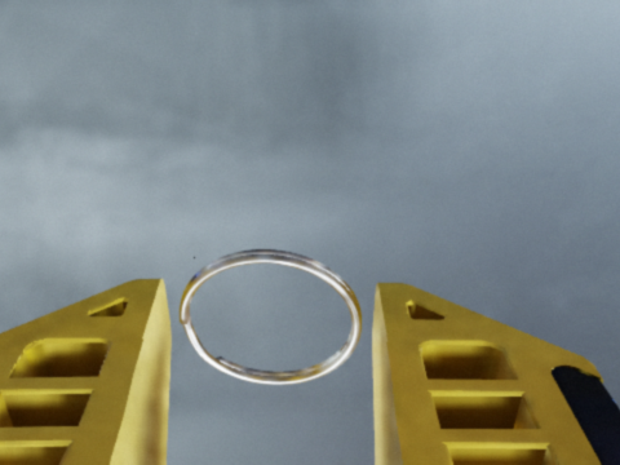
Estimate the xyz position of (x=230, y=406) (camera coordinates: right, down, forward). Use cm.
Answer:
(-1.9, 4.1, 22.2)

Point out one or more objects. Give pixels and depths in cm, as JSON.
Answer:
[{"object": "silver split ring", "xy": [218, 364], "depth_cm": 15.1}]

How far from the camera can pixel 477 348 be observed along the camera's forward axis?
0.123 metres

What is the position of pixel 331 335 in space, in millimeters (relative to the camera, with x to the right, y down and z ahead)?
(5, 22, 203)

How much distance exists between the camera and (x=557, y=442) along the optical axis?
10.1 cm

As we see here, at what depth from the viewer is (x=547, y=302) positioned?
0.197 meters

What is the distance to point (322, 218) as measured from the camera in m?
0.177

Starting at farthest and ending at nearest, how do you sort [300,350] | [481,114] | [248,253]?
[300,350]
[481,114]
[248,253]

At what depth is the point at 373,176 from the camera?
169mm

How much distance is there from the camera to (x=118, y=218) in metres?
0.176

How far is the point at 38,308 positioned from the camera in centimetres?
19.4

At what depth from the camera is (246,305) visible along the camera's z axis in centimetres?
19.5

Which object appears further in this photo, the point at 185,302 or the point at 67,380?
the point at 185,302

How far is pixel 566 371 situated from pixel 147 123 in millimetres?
81

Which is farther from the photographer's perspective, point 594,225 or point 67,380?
point 594,225

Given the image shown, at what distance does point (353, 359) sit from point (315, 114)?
0.071m

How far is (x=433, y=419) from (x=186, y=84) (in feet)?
0.243

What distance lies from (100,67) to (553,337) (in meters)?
0.113
